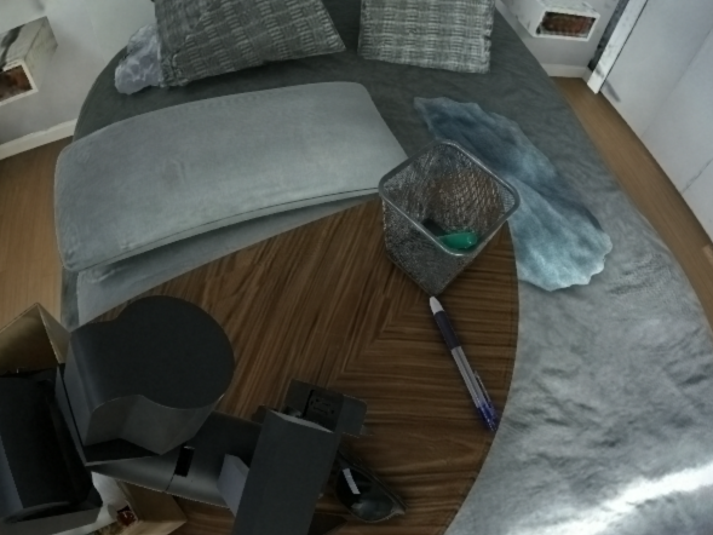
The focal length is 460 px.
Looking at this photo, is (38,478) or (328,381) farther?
(328,381)

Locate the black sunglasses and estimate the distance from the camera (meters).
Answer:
[374,501], 0.340 meters

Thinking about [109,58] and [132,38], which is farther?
[109,58]

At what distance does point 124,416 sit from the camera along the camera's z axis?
6.60 inches

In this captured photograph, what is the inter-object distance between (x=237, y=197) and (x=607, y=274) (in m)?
0.892

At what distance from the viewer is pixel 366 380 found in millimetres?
409

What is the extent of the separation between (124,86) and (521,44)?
4.709ft

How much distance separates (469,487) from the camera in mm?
361

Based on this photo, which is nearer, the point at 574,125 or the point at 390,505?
the point at 390,505

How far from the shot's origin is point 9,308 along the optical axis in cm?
144.0

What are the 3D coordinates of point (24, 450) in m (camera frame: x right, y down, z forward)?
(-0.156, 0.081, 0.164)

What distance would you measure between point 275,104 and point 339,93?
16.1 cm

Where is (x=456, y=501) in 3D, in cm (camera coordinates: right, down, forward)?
(8.4, 20.2, 35.5)

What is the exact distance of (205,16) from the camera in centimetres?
107.6

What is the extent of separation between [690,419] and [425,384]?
915 mm

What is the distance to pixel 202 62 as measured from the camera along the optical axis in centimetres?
113.4

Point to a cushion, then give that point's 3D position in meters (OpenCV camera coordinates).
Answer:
(206,17), at (-0.412, -0.672, 1.077)

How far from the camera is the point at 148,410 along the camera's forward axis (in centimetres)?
16.7

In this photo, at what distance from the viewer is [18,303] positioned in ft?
4.765

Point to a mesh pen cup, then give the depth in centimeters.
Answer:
[431, 229], 48.8 centimeters

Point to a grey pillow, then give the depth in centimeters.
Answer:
(148, 183), 76.6 centimeters
